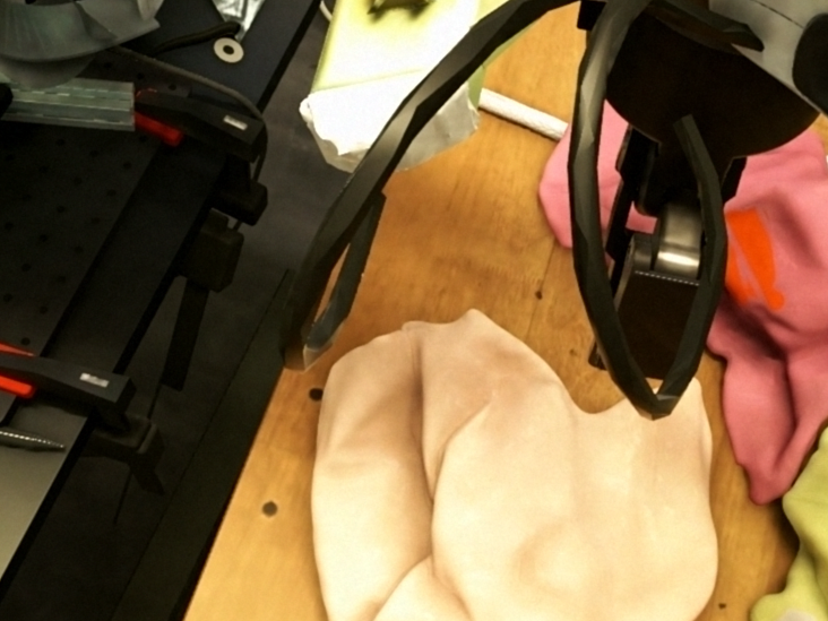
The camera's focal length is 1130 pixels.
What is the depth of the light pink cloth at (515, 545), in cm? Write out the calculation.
Real size ≈ 23.9 cm
Edges: (312, 515), (715, 576)
Apparent size = √((715 - 312)² + (576 - 515)²) = 408 px
Distance = focal length · real size / apparent size = 1130 · 23.9 / 408 = 66.2 cm
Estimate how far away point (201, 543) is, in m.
1.526
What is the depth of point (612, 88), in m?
0.318
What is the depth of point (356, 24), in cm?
26.7
